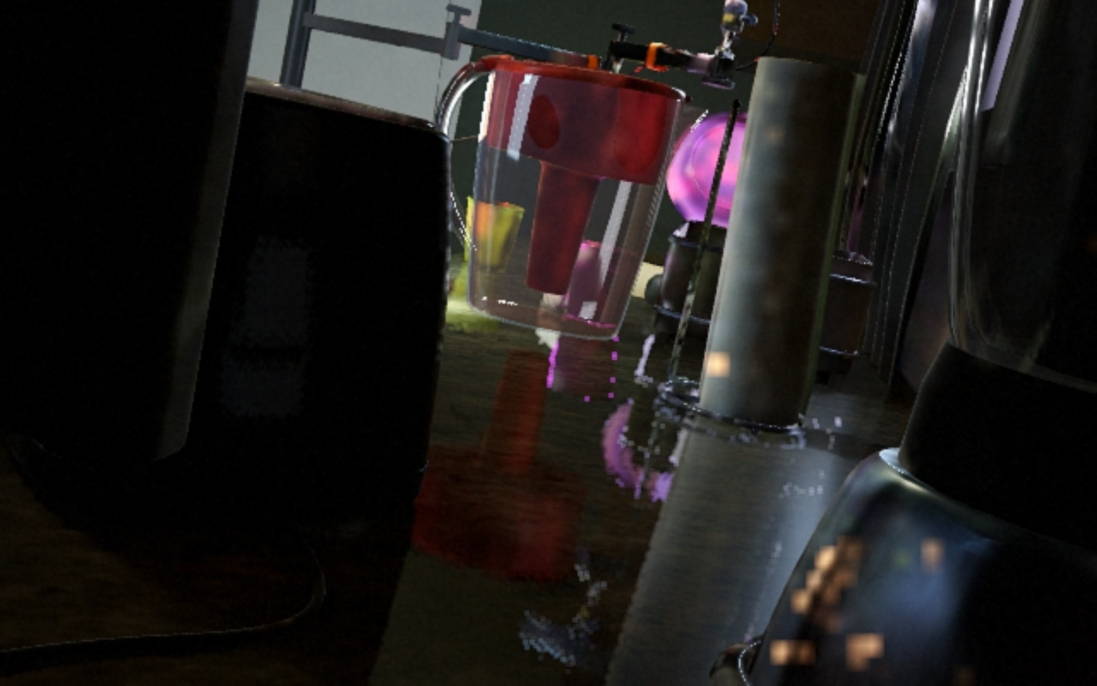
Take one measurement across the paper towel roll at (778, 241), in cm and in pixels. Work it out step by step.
Physical size ≈ 9.2 cm
Edge pixels: (726, 232), (834, 251)
Size in pixels = √((834 - 726)² + (251 - 232)²) = 110 px
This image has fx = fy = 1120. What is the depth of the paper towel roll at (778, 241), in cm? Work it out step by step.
Distance = focal length × physical size / size in pixels = 1120 × 9.2 / 110 = 93.7 cm
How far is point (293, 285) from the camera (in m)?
0.476
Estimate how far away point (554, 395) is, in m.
0.858
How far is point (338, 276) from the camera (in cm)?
48.7
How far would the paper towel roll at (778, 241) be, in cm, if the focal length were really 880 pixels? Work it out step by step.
Distance = focal length × physical size / size in pixels = 880 × 9.2 / 110 = 73.6 cm
